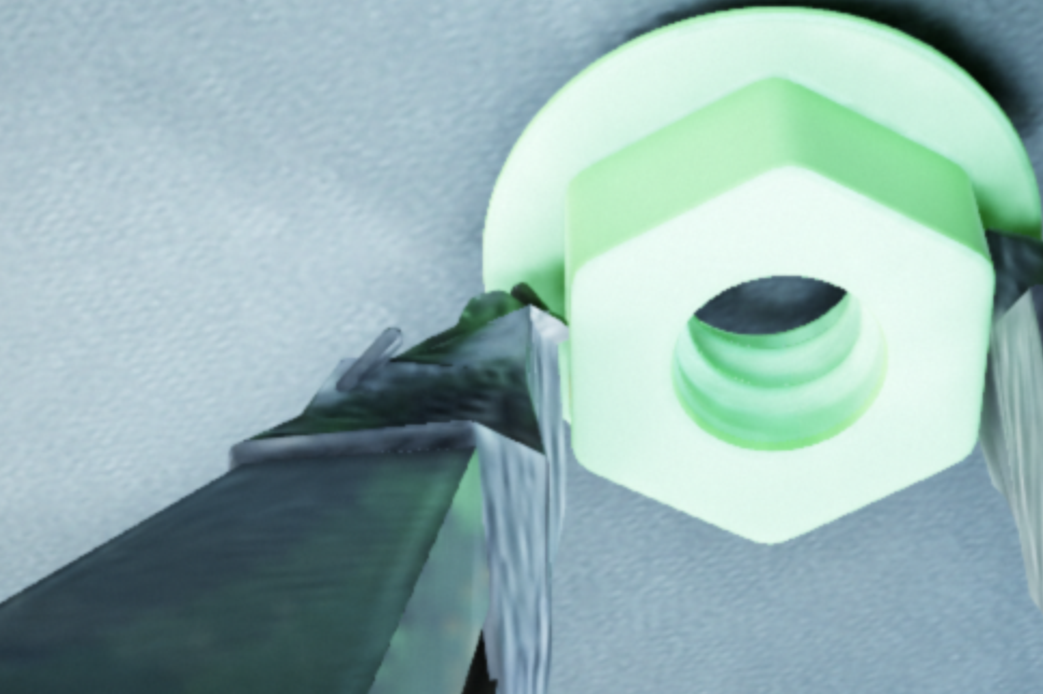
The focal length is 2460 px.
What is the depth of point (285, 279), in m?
0.163
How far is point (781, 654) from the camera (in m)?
0.186
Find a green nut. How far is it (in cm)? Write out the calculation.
Position in the image: (828, 423)
Opposite edges: (672, 506), (834, 10)
Apparent span = sqrt((834 - 672)**2 + (506 - 10)**2) = 522 px
Physical span ~ 3.1 cm
Depth = focal length * physical span / apparent span = 2460 * 3.1 / 522 = 14.6 cm
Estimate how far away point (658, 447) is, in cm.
14.6
